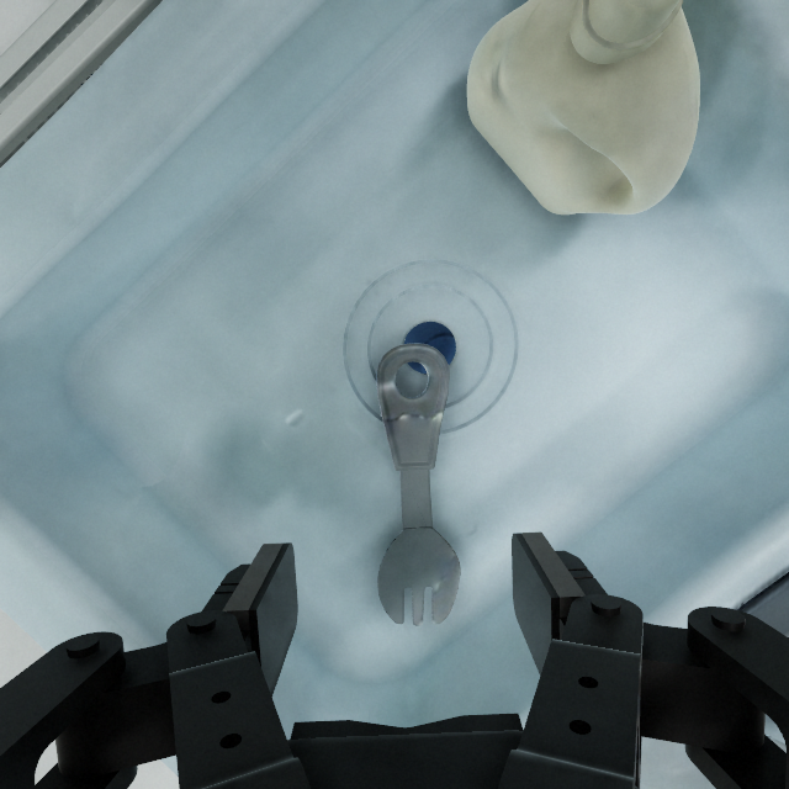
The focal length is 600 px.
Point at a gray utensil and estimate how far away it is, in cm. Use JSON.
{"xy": [414, 429], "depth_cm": 20.7}
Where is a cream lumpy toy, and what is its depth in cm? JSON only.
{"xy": [573, 115], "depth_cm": 12.0}
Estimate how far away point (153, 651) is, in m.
0.109
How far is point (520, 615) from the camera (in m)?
0.144
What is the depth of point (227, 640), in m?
0.102
